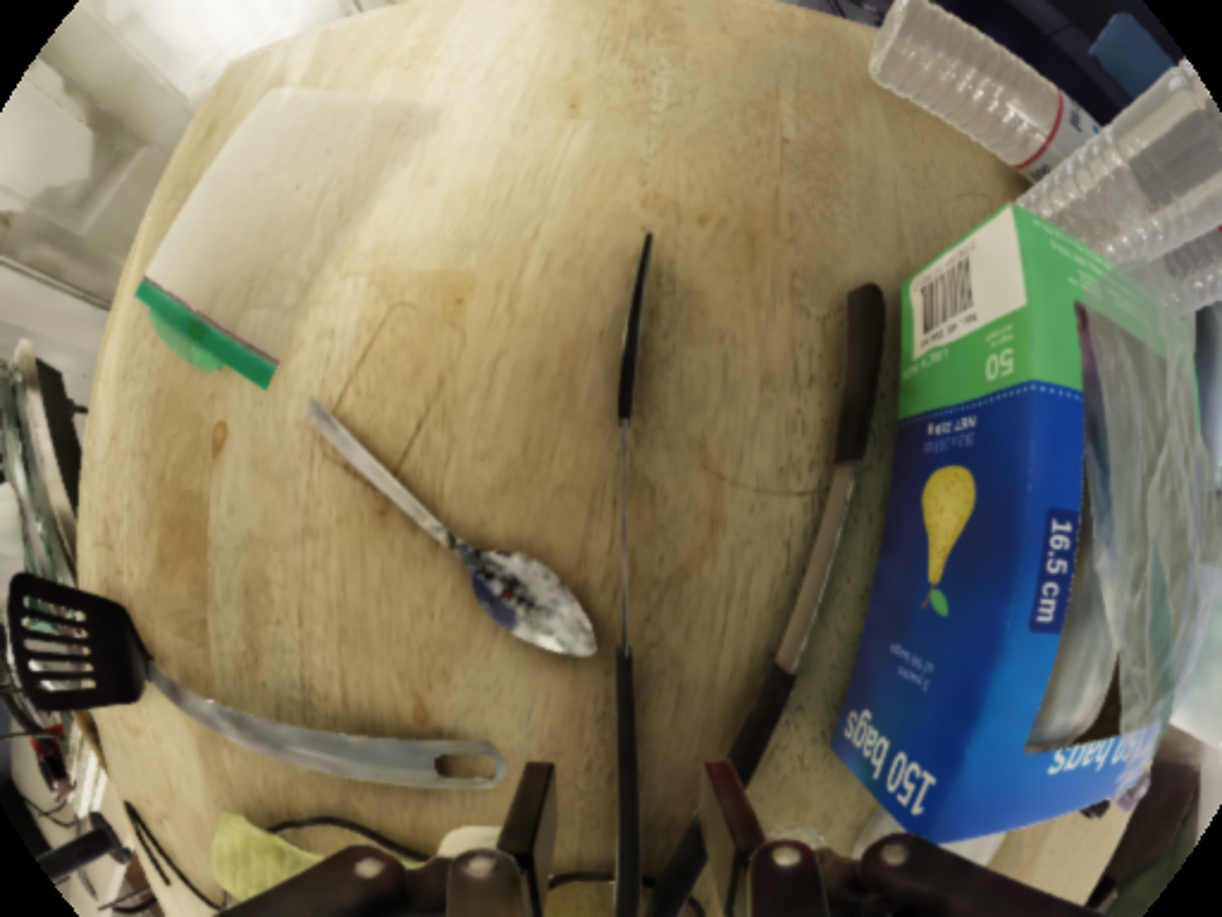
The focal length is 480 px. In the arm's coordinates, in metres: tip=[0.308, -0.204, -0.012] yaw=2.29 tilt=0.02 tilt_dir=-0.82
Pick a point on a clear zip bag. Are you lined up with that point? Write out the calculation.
Clear zip bag: at (294, 199)
Going straight down, the gripper lands at: (626, 734)
Error right in the picture ≈ -0.169 m
Error up in the picture ≈ 0.226 m
Picture right, in the arm's axes = (cos(yaw), sin(yaw)) = (cos(2.29), sin(2.29)) = (-0.659, 0.752)
Picture up, in the arm's axes = (-sin(yaw), cos(yaw)) = (-0.752, -0.659)
Move = error right × picture right + error up × picture up = -0.169 × (-0.659, 0.752) + 0.226 × (-0.752, -0.659) = (-0.059, -0.276) m
Goal = tip + move = (0.308, -0.204) + (-0.059, -0.276) = (0.249, -0.480) m
Length of the move = √((-0.059)² + (-0.276)²) = 0.282 m
Lined up (within 0.02 m)? 0.282 ≥ 0.02, so no
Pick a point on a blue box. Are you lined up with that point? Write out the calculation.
Blue box: at (939, 567)
Going straight down, the gripper lands at: (626, 734)
Error right in the picture ≈ 0.099 m
Error up in the picture ≈ 0.053 m
Picture right, in the arm's axes = (cos(yaw), sin(yaw)) = (cos(2.29), sin(2.29)) = (-0.659, 0.752)
Picture up, in the arm's axes = (-sin(yaw), cos(yaw)) = (-0.752, -0.659)
Move = error right × picture right + error up × picture up = 0.099 × (-0.659, 0.752) + 0.053 × (-0.752, -0.659) = (-0.105, 0.040) m
Goal = tip + move = (0.308, -0.204) + (-0.105, 0.040) = (0.203, -0.164) m
Length of the move = √((-0.105)² + 0.040²) = 0.112 m
Lined up (within 0.02 m)? 0.112 ≥ 0.02, so no
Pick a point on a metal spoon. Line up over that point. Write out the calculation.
Metal spoon: at (542, 614)
Going straight down, the gripper lands at: (626, 734)
Error right in the picture ≈ -0.029 m
Error up in the picture ≈ 0.035 m
Picture right, in the arm's axes = (cos(yaw), sin(yaw)) = (cos(2.29), sin(2.29)) = (-0.659, 0.752)
Picture up, in the arm's axes = (-sin(yaw), cos(yaw)) = (-0.752, -0.659)
Move = error right × picture right + error up × picture up = -0.029 × (-0.659, 0.752) + 0.035 × (-0.752, -0.659) = (-0.007, -0.045) m
Goal = tip + move = (0.308, -0.204) + (-0.007, -0.045) = (0.301, -0.249) m
Length of the move = √((-0.007)² + (-0.045)²) = 0.046 m
Lined up before moving (within 0.02 m)? 0.046 ≥ 0.02, so no
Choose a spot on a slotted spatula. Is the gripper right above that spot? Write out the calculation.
Slotted spatula: at (118, 674)
Going straight down, the gripper lands at: (626, 734)
Error right in the picture ≈ -0.298 m
Error up in the picture ≈ -0.038 m (measured parallel to the ground, though from here the point appears above the landing spot)
Picture right, in the arm's axes = (cos(yaw), sin(yaw)) = (cos(2.29), sin(2.29)) = (-0.659, 0.752)
Picture up, in the arm's axes = (-sin(yaw), cos(yaw)) = (-0.752, -0.659)
Move = error right × picture right + error up × picture up = -0.298 × (-0.659, 0.752) + (-0.038) × (-0.752, -0.659) = (0.225, -0.199) m
Goal = tip + move = (0.308, -0.204) + (0.225, -0.199) = (0.533, -0.403) m
Length of the move = √(0.225² + (-0.199)²) = 0.300 m
Lined up (within 0.02 m)? 0.300 ≥ 0.02, so no
